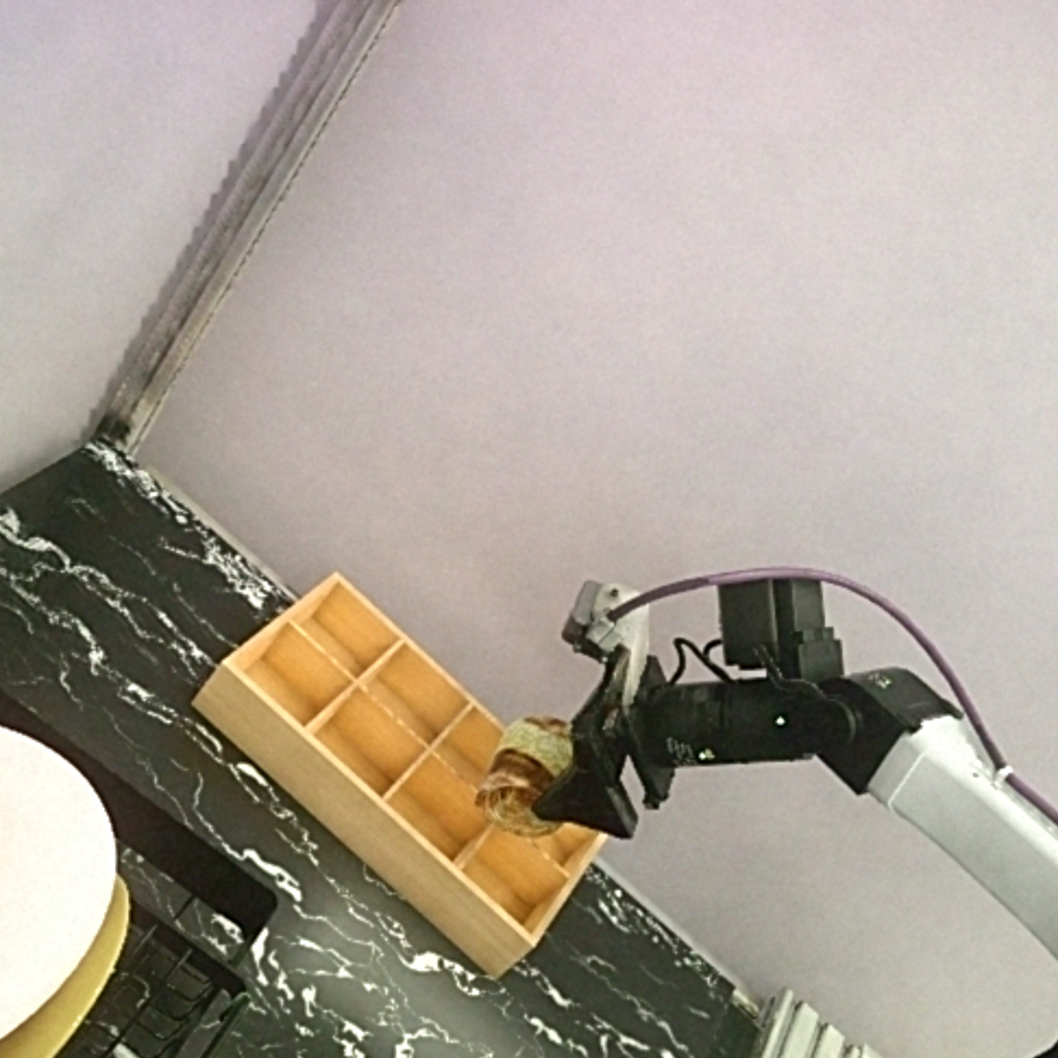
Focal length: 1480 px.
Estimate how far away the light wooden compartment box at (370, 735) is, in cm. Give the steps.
Physical size ~ 31.3 cm
Opposite edges: (259, 633), (559, 908)
Apparent size = sqrt((559 - 259)**2 + (908 - 633)**2) = 407 px
Distance = focal length * physical size / apparent size = 1480 * 31.3 / 407 = 113.8 cm
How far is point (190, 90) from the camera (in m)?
0.945
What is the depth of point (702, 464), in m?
1.124
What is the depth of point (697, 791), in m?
1.271
